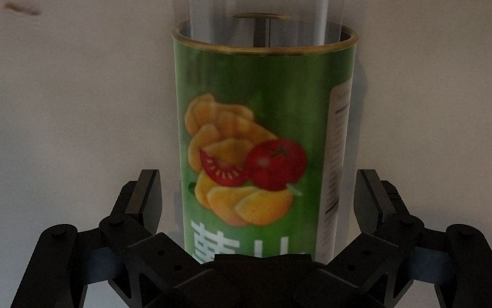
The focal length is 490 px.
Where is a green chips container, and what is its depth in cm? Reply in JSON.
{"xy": [292, 129], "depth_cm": 16.2}
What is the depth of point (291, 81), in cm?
15.5
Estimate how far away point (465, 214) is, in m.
0.26
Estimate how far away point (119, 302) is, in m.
0.28
